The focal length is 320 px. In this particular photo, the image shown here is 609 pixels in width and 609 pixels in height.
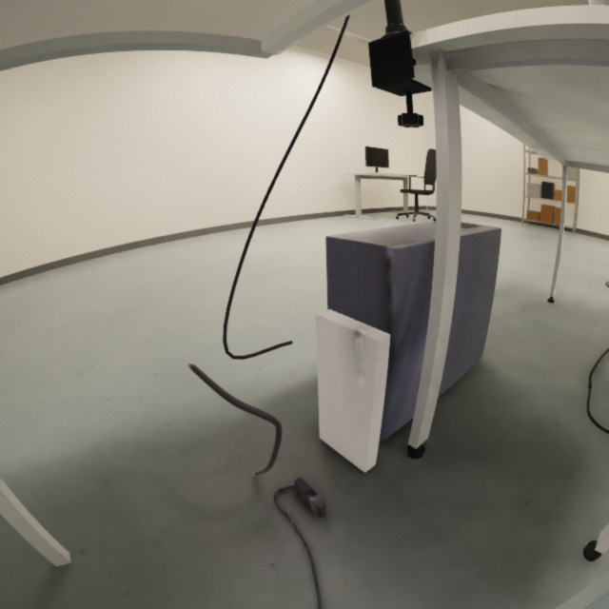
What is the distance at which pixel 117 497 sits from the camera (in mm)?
472

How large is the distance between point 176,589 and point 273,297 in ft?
4.282

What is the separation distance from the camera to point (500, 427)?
0.608 metres

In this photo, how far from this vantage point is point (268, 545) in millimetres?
409

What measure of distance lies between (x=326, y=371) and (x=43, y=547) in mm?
614

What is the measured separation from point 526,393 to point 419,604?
2.109 ft

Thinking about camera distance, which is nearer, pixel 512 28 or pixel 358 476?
pixel 512 28

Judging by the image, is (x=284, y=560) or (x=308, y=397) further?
(x=308, y=397)

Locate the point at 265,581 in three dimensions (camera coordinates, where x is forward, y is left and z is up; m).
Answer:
(0.345, 0.058, -0.420)

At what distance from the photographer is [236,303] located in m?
1.481

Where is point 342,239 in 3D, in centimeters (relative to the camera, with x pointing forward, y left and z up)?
(56.4, -6.9, 11.9)

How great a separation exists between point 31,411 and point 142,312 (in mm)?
801

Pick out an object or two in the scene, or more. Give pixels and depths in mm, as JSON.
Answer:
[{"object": "white rectangular box", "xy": [355, 408], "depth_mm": 524}, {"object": "power pack", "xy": [311, 501], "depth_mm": 465}]

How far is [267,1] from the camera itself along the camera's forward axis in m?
0.214

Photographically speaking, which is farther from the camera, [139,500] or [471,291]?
[471,291]

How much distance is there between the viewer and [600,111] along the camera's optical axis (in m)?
0.345

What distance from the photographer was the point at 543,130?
63.2 cm

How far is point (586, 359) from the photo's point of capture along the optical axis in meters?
0.789
